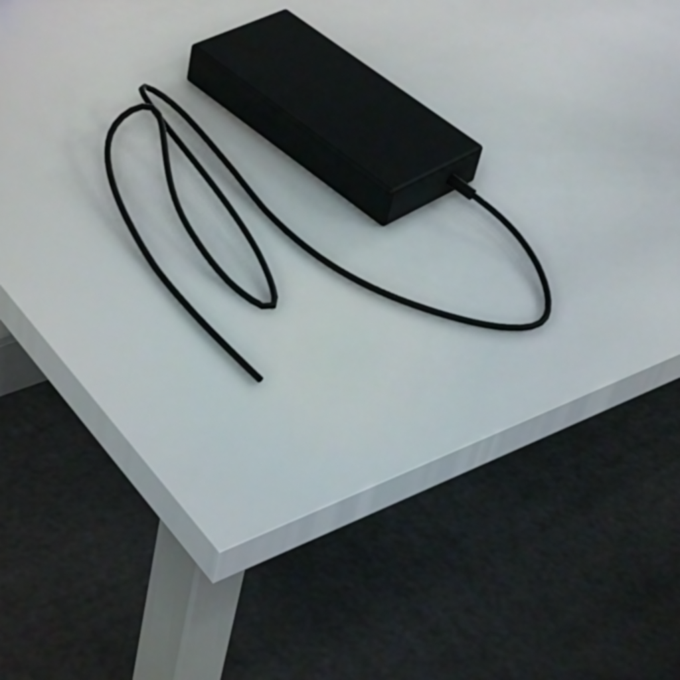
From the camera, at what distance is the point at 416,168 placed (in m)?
1.100

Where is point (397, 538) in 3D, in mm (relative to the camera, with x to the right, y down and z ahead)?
(63, 217, 1928)

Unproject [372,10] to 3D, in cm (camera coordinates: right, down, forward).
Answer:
(2.4, -24.1, 128.7)

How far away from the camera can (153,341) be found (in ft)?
3.230

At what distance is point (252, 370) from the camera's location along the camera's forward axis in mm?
974

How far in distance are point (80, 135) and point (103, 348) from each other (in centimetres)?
19.6

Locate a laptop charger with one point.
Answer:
(326, 84)

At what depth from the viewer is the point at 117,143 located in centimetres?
111.3

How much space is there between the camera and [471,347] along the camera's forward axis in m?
1.030

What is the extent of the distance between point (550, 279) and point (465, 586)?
2.816ft

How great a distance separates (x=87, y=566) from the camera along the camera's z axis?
1820 millimetres

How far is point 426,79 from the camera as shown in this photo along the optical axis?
1.233m

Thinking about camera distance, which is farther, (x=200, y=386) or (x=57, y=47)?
(x=57, y=47)

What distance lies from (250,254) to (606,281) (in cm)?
22.5

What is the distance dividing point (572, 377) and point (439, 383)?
0.083 meters

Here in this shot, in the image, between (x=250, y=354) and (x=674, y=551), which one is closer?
(x=250, y=354)

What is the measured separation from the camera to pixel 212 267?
1034 millimetres

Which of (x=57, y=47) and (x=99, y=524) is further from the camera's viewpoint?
(x=99, y=524)
